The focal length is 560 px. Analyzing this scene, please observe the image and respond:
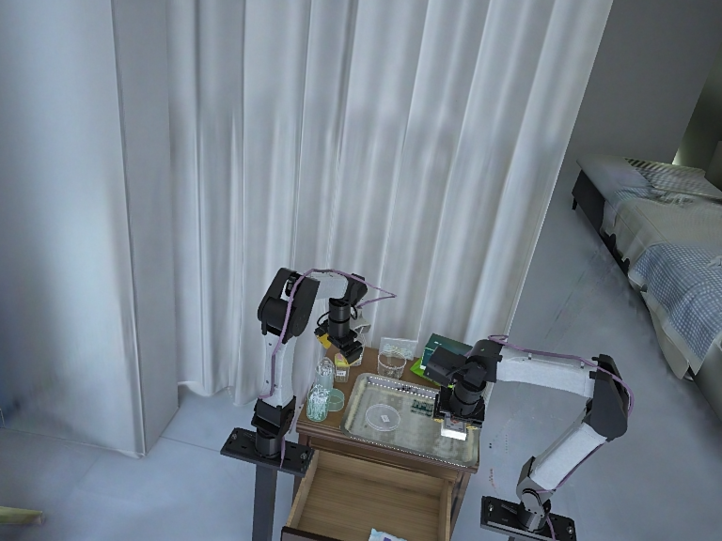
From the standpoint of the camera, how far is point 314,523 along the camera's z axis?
1.467 m

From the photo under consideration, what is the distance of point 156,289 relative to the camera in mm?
1747

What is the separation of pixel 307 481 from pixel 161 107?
110.0 centimetres

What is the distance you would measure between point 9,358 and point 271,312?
1.131m

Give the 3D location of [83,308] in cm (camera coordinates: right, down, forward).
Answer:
(-82.0, 11.2, 165.0)

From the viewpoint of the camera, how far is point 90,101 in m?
1.355

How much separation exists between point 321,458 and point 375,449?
10.01 inches

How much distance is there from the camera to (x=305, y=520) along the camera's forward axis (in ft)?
4.827

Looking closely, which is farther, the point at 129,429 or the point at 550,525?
the point at 129,429

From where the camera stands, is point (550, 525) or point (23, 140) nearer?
point (550, 525)

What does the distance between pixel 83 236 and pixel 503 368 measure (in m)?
1.167

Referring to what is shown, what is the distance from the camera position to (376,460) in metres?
1.485

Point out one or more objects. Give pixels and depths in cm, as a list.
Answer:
- clear round lid (384, 414): 149.5 cm

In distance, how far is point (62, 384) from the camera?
180.0cm

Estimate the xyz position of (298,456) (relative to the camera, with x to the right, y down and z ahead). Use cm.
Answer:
(-14.8, 44.2, 132.2)

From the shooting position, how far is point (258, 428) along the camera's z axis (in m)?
1.306

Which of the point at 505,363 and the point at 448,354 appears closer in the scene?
the point at 505,363

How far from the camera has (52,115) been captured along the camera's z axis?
1384mm
